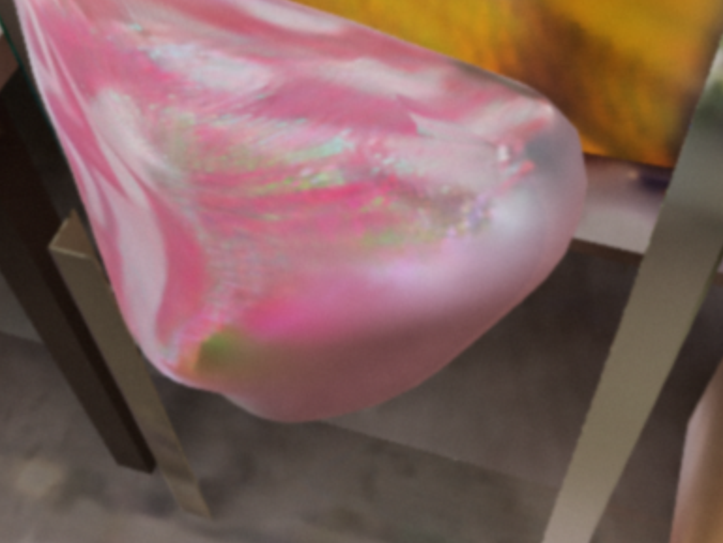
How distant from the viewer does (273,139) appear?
505mm

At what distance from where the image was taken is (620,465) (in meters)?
0.799

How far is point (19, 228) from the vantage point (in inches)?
34.32

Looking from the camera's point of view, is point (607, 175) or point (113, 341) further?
point (113, 341)

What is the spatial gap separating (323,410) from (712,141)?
1.240 feet

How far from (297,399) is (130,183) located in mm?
225

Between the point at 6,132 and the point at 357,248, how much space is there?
427mm

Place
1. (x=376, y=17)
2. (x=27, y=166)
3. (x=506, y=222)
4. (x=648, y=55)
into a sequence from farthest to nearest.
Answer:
(x=27, y=166)
(x=376, y=17)
(x=648, y=55)
(x=506, y=222)

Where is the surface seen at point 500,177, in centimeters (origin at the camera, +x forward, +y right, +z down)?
(48.5, 6.9, -4.7)

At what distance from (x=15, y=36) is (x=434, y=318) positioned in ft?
1.038

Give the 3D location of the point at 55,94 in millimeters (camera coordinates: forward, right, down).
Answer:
(560, -174, -100)

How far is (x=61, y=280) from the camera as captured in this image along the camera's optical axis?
0.964 meters

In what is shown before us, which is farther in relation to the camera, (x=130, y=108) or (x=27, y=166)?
(x=27, y=166)

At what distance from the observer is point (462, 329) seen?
2.017 feet

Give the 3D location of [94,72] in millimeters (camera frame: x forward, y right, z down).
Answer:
(507, -137, -102)

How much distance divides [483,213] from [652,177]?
0.744 feet

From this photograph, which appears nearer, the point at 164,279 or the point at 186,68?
the point at 186,68

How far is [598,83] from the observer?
61.4 cm

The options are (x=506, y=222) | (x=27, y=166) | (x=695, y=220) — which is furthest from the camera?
(x=27, y=166)

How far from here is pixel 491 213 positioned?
49.4cm

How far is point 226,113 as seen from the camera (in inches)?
19.95

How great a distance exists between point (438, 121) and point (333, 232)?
3.22 inches

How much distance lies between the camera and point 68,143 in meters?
0.607
